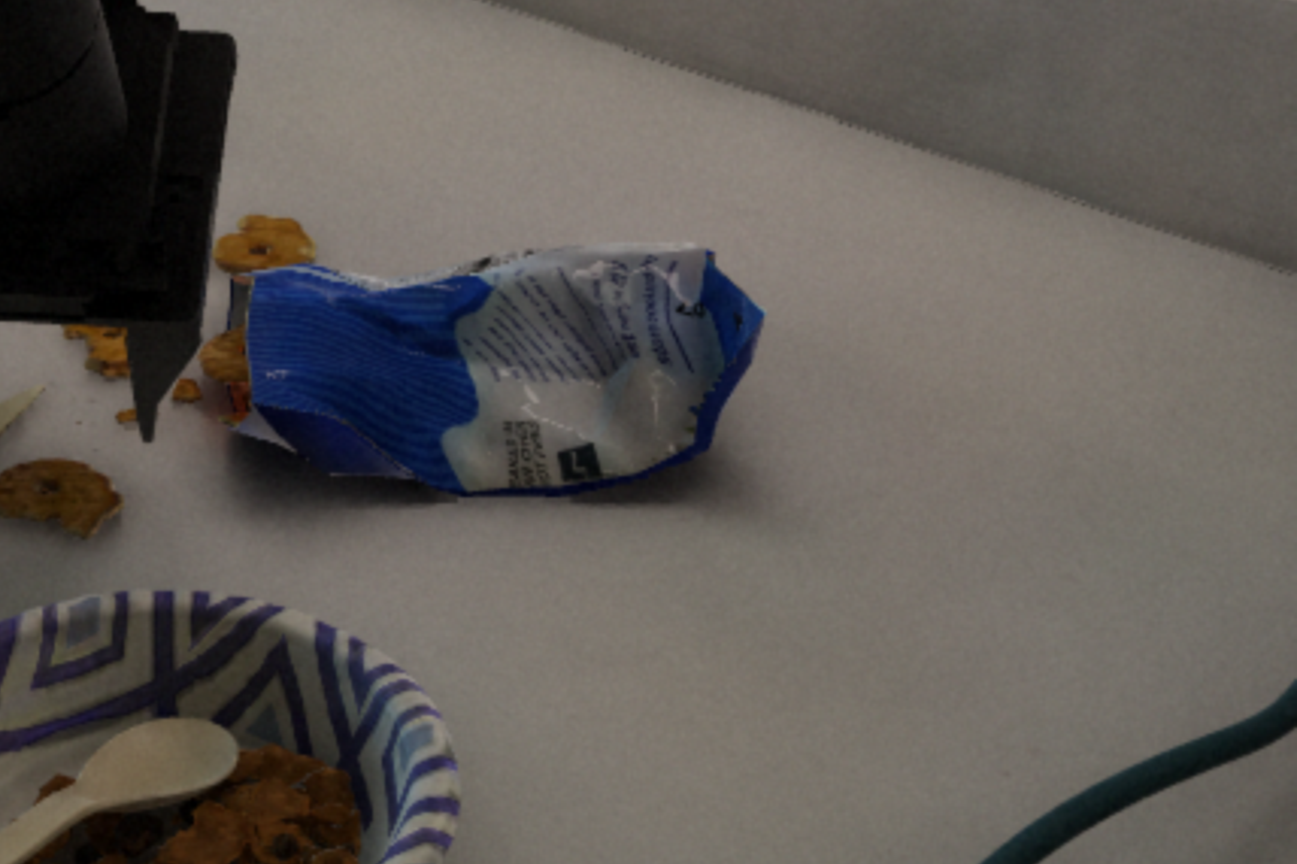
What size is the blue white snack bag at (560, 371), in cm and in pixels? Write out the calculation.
Physical size: about 17.2 cm
Endpoints: (230, 394), (753, 358)
Apparent size = sqrt((753 - 230)^2 + (394 - 358)^2) = 524 px
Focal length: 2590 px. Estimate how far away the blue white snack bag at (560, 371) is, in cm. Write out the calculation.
Distance = focal length * physical size / apparent size = 2590 * 17.2 / 524 = 85.0 cm
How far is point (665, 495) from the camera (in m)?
0.821
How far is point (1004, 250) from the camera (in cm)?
96.4
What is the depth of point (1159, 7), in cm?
94.8
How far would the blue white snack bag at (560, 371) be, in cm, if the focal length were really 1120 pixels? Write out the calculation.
Distance = focal length * physical size / apparent size = 1120 * 17.2 / 524 = 36.8 cm
